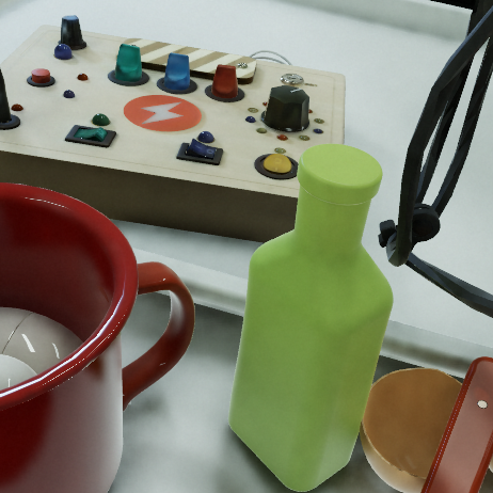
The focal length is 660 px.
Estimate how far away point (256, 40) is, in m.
0.535
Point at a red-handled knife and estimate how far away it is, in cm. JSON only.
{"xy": [456, 449], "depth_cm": 20.2}
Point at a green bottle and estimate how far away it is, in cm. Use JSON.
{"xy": [336, 303], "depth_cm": 17.4}
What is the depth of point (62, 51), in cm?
38.1
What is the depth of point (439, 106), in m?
0.179
